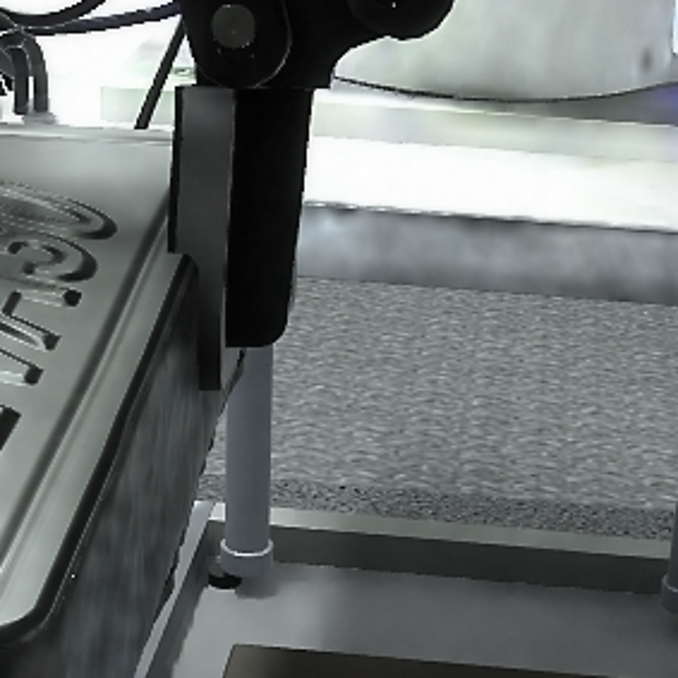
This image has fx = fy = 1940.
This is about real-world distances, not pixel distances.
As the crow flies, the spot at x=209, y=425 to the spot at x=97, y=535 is 0.064 metres.
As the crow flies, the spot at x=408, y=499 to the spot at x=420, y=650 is 0.463 metres.
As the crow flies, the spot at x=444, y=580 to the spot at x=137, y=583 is 1.690 metres.
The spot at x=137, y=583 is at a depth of 0.204 metres.
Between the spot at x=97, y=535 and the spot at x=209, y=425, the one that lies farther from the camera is the spot at x=209, y=425.
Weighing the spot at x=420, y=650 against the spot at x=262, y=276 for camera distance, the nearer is the spot at x=262, y=276.
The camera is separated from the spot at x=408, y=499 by 2.199 metres.
